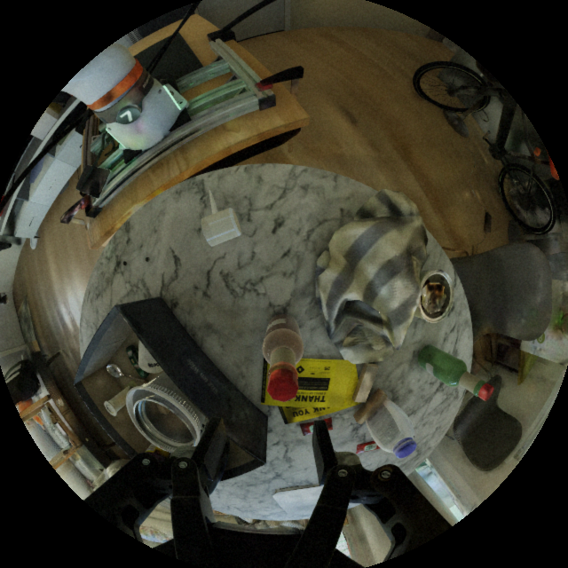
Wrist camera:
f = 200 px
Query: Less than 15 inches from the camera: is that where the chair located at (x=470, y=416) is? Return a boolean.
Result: False
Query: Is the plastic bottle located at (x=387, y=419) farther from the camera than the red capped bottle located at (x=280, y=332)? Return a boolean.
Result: True
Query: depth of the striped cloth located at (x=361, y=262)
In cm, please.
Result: 24.8 centimeters.
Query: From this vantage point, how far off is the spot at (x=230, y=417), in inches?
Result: 9.6 inches.
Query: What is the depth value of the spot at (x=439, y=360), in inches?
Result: 10.2 inches.
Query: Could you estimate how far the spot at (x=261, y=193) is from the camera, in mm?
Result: 306 millimeters.
